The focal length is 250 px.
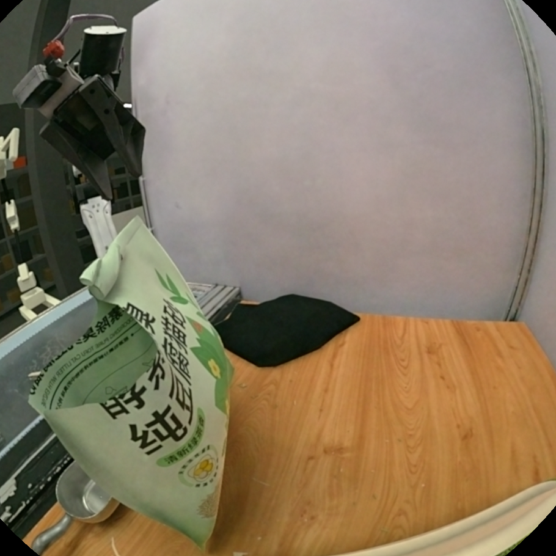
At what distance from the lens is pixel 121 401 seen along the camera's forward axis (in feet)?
0.272

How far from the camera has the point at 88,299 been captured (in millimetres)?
666

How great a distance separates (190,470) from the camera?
0.370 ft

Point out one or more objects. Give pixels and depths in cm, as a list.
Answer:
- grey scoop (73, 473): 17.0 cm
- black cloth (292, 318): 50.4 cm

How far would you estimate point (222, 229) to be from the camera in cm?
62.6

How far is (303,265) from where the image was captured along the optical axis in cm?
59.2

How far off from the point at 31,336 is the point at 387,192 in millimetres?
983

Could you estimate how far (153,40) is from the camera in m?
0.436

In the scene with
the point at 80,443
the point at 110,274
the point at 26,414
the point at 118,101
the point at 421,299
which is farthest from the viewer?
the point at 421,299

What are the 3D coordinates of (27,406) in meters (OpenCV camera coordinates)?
(-0.464, 0.247, 0.263)

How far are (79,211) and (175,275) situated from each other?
0.339 meters

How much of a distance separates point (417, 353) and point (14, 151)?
1.087m

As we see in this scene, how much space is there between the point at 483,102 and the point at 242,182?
57.2 cm

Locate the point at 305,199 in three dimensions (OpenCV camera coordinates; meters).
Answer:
(0.060, -0.168, 0.525)

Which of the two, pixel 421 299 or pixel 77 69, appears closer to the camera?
pixel 77 69

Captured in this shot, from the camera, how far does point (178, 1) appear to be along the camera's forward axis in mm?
360

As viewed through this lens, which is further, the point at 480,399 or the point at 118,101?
the point at 480,399

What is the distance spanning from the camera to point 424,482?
18.7 centimetres
